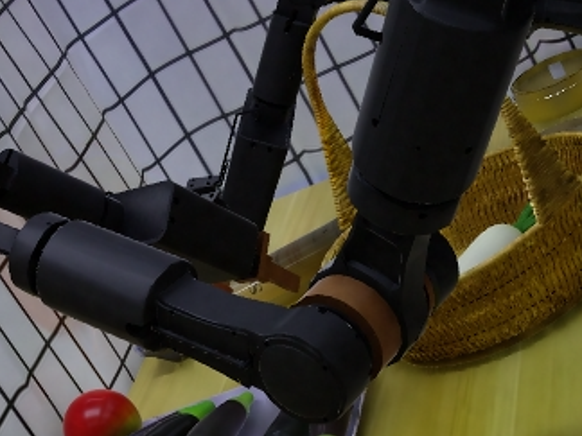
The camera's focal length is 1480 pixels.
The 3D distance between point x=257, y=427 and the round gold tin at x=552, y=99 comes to 0.52 metres.
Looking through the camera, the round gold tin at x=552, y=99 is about 1.56 metres away.
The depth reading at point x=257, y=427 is 1.27 metres.
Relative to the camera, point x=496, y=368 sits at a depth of 1.16 metres.
